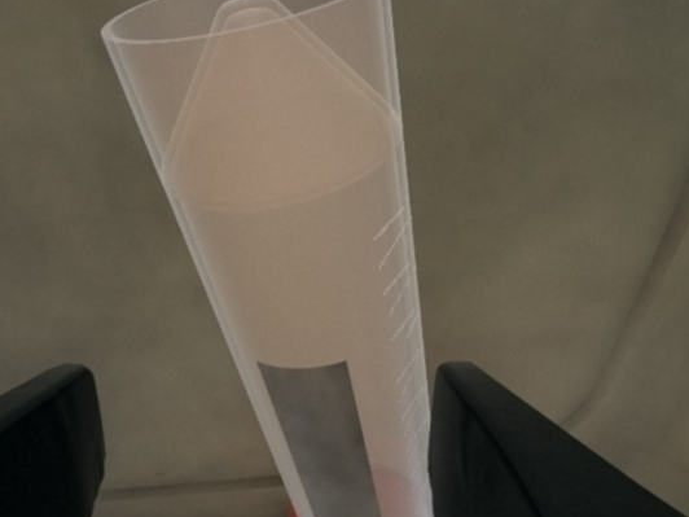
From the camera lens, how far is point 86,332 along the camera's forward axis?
97 millimetres

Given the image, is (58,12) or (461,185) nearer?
(58,12)

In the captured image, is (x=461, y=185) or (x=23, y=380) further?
(x=23, y=380)

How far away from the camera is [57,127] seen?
71 mm

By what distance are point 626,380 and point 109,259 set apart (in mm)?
111

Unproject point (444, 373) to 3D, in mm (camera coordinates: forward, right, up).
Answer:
(77, 15, -17)

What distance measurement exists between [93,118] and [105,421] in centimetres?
7.6

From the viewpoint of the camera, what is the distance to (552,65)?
72 mm

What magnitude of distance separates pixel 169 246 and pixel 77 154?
2.1cm

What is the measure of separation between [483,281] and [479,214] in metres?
0.02

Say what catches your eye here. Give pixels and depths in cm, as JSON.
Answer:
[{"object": "red capped tube", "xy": [286, 204], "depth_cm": 4.8}]

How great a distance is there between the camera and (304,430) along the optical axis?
7.1 centimetres

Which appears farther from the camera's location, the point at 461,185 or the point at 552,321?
the point at 552,321

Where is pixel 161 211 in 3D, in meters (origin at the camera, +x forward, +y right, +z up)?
(0.081, -0.030, 0.008)

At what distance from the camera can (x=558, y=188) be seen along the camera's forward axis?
0.09 m

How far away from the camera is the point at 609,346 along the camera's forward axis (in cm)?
11.3

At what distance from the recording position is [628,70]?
7.3 cm

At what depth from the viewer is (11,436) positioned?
6.0 cm
